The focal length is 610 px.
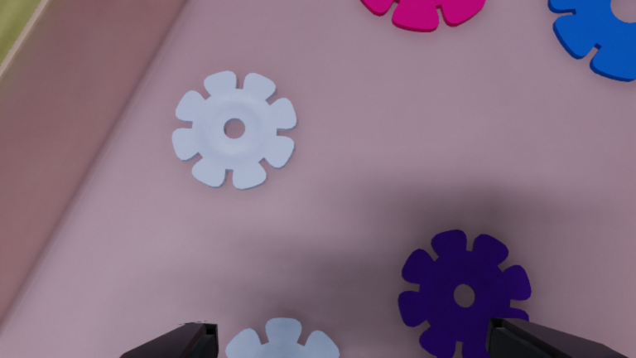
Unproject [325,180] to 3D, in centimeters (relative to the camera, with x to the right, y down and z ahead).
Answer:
(0.2, 0.0, 15.5)

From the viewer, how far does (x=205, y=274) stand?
149 millimetres

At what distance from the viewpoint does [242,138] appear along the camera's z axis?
0.155 metres

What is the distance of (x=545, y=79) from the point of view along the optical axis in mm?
162

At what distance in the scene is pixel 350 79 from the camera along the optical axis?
0.529 feet

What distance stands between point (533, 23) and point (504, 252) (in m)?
0.064

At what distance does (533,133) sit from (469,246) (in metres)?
0.035

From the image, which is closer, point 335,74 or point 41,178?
point 41,178

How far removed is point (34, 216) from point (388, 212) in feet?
0.277

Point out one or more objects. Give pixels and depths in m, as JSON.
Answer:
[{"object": "purple snowflake block", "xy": [433, 285], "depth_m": 0.147}, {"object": "white snowflake block", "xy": [259, 121], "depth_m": 0.157}]

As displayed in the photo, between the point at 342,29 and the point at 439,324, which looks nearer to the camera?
the point at 439,324

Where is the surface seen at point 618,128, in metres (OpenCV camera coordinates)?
(0.078, -0.013, 0.159)

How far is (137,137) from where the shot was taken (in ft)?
0.515

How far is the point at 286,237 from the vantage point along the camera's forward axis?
151 millimetres

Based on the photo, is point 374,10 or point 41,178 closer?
point 41,178

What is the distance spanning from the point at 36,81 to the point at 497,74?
112 mm

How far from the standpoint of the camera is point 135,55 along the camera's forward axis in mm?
154

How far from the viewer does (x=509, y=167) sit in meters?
0.156
